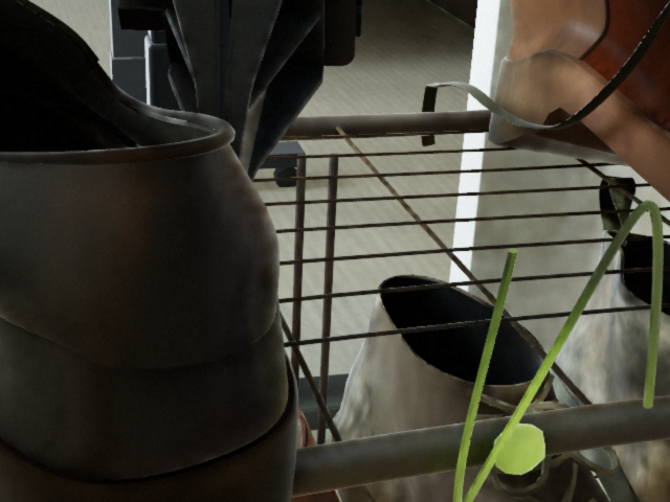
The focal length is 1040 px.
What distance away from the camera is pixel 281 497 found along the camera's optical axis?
25.2 centimetres

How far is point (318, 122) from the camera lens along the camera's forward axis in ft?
1.734

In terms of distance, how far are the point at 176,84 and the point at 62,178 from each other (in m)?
0.135

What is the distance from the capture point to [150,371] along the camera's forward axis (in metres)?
0.211

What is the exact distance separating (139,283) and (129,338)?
0.038 ft

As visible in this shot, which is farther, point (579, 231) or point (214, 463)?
point (579, 231)

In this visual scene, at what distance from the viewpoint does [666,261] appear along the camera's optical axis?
640 mm

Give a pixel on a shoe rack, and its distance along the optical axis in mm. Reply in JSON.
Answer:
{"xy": [320, 474], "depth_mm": 266}

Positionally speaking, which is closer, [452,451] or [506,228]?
[452,451]

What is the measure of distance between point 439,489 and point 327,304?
12.6cm

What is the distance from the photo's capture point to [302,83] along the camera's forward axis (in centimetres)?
33.6

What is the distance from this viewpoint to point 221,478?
0.231 m

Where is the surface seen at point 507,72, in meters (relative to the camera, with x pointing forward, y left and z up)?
(0.503, -0.082, 0.086)

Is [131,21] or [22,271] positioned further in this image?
[131,21]

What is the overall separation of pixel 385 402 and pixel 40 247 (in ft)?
1.123

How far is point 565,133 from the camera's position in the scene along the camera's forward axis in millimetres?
464

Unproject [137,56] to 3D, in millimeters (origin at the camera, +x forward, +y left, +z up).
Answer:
(1716, 325, 320)

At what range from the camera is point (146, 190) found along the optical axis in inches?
7.86
